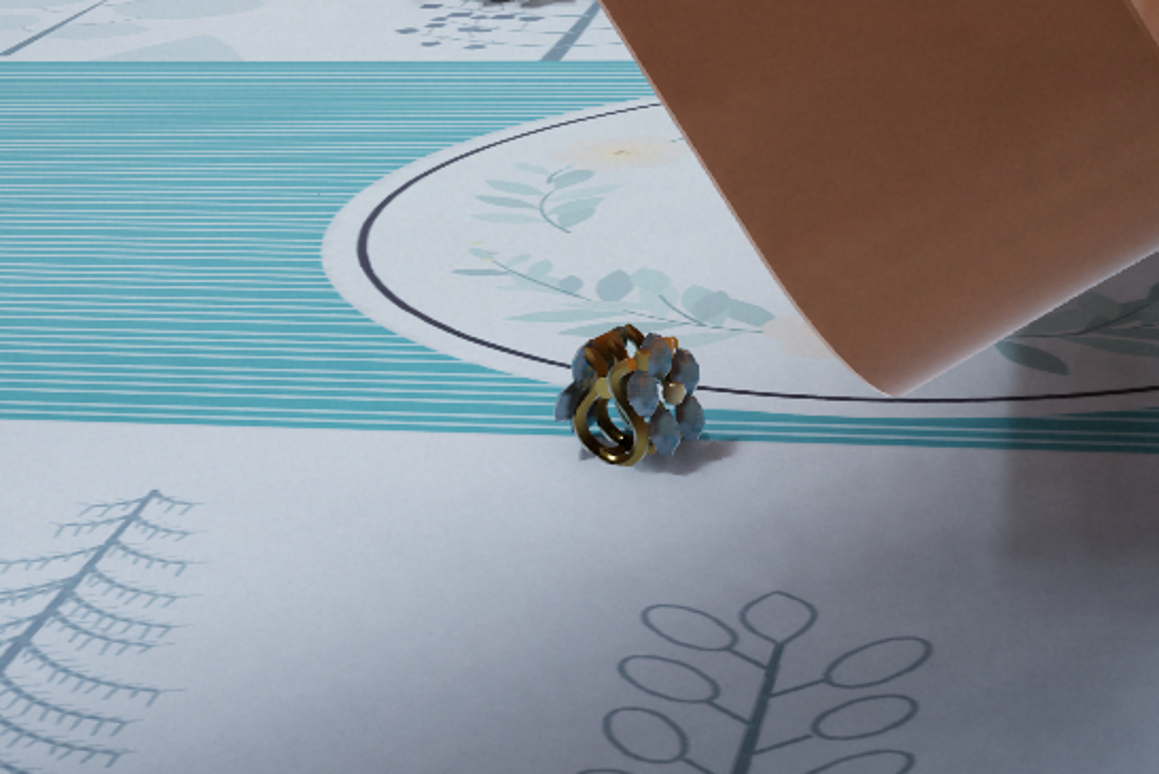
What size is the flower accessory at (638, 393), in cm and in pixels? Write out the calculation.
Actual size ≈ 1.9 cm
Endpoints: (555, 404), (696, 387)
Size in pixels = √((696 − 555)² + (404 − 387)²) = 142 px
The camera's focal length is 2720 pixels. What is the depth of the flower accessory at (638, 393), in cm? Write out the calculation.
Depth = focal length × actual size ÷ size in pixels = 2720 × 1.9 ÷ 142 = 36.4 cm
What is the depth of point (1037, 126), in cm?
28.5
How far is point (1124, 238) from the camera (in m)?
0.298
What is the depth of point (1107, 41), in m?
0.280
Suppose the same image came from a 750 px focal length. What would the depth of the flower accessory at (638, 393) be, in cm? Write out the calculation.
Depth = focal length × actual size ÷ size in pixels = 750 × 1.9 ÷ 142 = 10.0 cm
